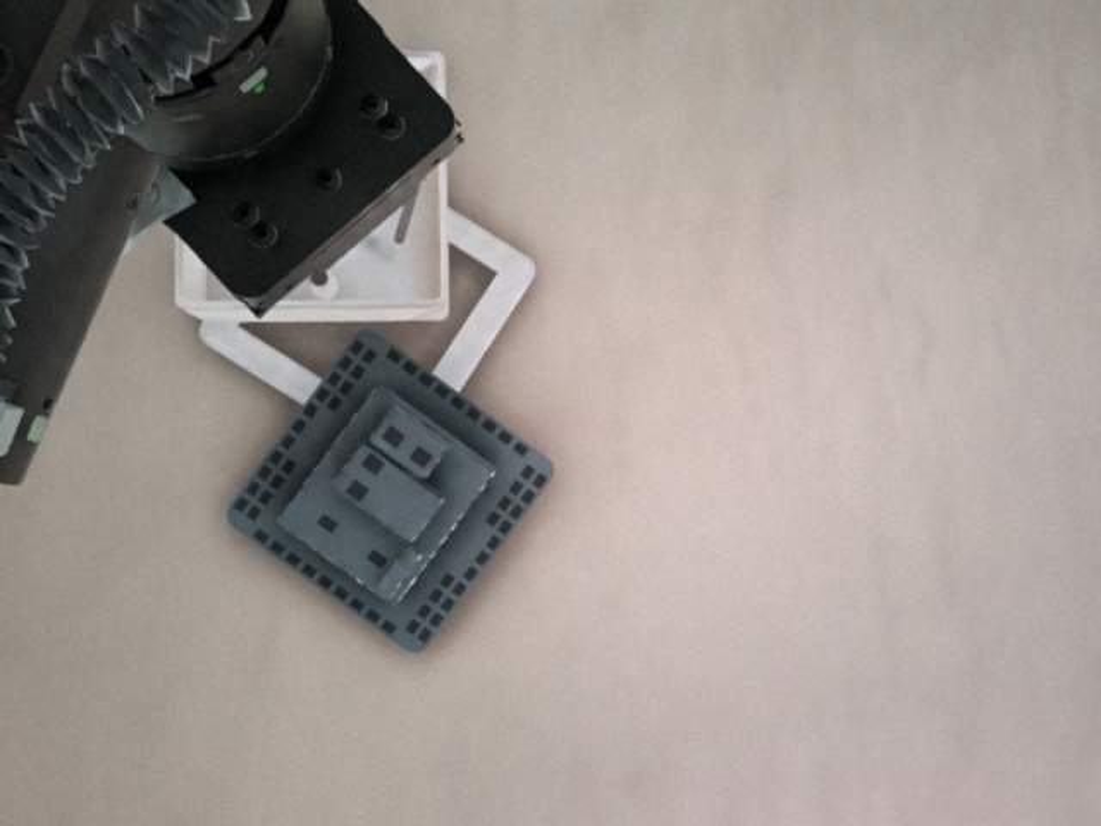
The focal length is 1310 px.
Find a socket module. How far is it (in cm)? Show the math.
Location: (408, 493)
Edges: (292, 420), (488, 564)
Size in the image = √((488 − 292)² + (564 − 420)²) = 243 px
Physical size ≈ 8.2 cm
Distance from the camera = focal length × physical size / size in the image = 1310 × 8.2 / 243 = 44.2 cm
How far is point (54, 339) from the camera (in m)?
0.206
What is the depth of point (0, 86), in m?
0.172
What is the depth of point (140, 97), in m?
0.153
